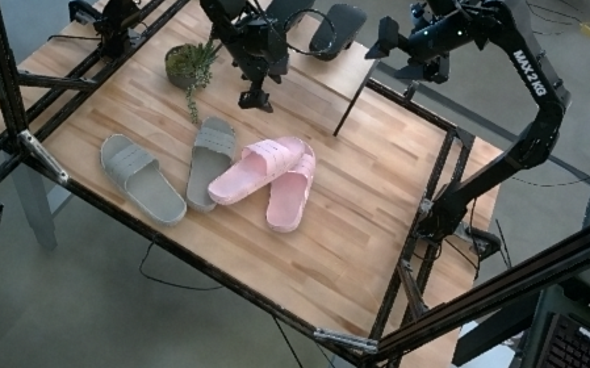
Comparing how far the pink slide @ (281, 155) and the point at (414, 137) are from the camera, the farther is the point at (414, 137).
Seen from the camera, the grey slide @ (170, 208) lies at a depth of 1074 millimeters.
The distance between the lens and the point at (241, 112) is 1295 millimeters.
